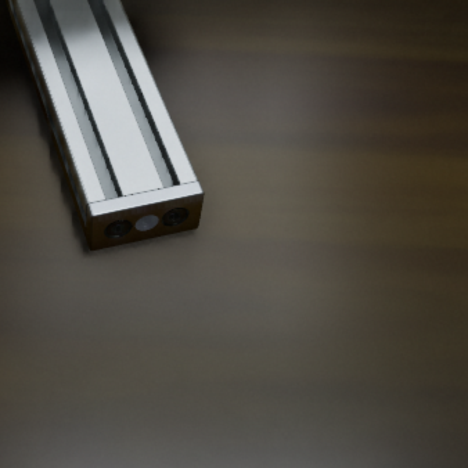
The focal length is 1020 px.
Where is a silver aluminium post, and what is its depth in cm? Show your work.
Location: (136, 180)
Opposite edges: (50, 131), (161, 94)
Size in pixels = √((161 - 50)² + (131 - 94)²) = 117 px
Physical size ≈ 6.4 cm
Distance from the camera = focal length × physical size / size in pixels = 1020 × 6.4 / 117 = 55.8 cm
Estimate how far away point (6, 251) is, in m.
0.524
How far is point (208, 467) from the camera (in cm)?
45.8
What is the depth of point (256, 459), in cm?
46.0
